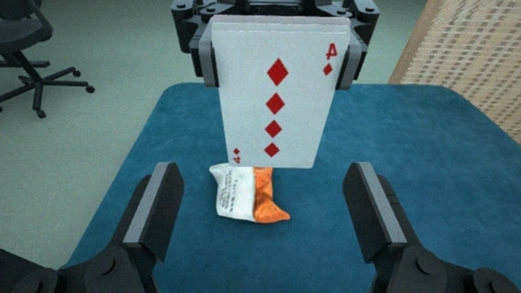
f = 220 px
Query: Advance the TCP 4 cm along its approach direction: would it remain short of the playing card near [273, 101]?
1: No
2: Yes
Result: 1
Query: Give the depth of point [363, 30] relative to the camera.
1: 12.6 cm
2: 89.2 cm
3: 46.5 cm
4: 24.2 cm
Result: 1
Query: Which way must you shift to be aligned with point [363, 30]: left or right?
1: left
2: right
Result: 2
Query: How far ahead of the fingertips is point [244, 71], measured along the gripper's pointing direction?
1: 2.5 cm
2: 4.3 cm
Result: 1
Query: If the gripper were to line up with point [378, 161], would it shift left or right?
1: right
2: left
Result: 1
